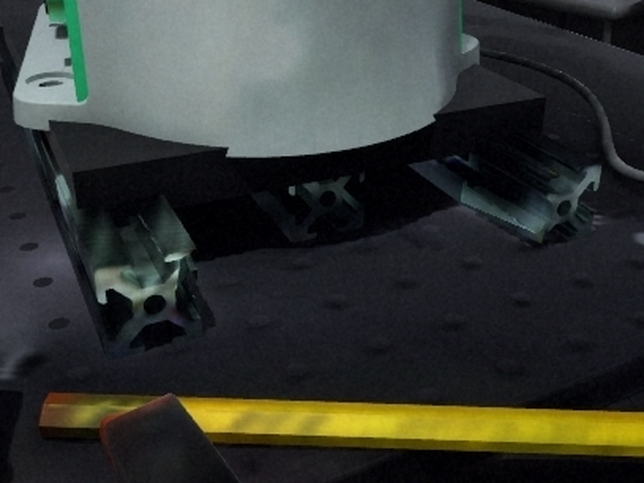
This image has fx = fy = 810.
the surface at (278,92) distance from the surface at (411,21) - 5.3 centimeters.
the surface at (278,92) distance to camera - 24.7 centimeters.
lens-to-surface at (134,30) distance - 25.0 centimeters.
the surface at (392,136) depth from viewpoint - 26.4 centimeters.
